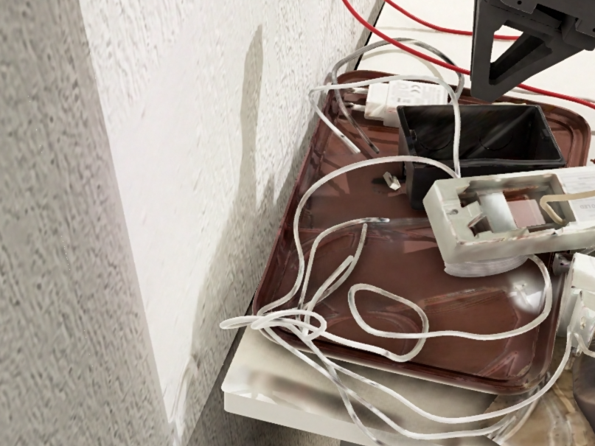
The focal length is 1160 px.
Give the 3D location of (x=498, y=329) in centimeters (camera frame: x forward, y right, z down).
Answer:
(65.8, 11.5, 6.1)

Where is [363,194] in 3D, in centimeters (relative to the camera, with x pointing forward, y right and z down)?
(74.7, 4.3, -1.8)

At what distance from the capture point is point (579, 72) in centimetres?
86.9

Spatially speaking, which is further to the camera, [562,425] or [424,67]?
[424,67]

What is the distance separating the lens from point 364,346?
600mm

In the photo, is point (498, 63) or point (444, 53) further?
point (444, 53)

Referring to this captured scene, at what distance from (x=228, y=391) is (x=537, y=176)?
226 millimetres

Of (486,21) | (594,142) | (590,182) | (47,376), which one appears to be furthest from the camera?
(594,142)

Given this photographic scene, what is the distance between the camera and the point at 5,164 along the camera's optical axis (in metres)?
0.40

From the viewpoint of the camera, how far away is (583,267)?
66.4 centimetres

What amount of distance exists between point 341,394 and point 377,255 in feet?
0.37

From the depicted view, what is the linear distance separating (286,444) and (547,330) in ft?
1.04

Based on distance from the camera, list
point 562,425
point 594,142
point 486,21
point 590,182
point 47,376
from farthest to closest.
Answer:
1. point 594,142
2. point 590,182
3. point 486,21
4. point 562,425
5. point 47,376

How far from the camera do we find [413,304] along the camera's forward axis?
0.66m

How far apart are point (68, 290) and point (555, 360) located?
11.74 inches

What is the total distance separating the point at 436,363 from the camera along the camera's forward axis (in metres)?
0.64

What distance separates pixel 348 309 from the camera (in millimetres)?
669

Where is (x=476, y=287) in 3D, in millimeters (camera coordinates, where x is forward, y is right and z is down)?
(684, 107, 39)

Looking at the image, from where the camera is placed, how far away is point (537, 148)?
762mm

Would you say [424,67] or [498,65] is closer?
[498,65]

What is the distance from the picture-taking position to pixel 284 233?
0.71 metres

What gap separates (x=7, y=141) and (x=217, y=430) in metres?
0.35

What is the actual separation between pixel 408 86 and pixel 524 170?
12.8cm
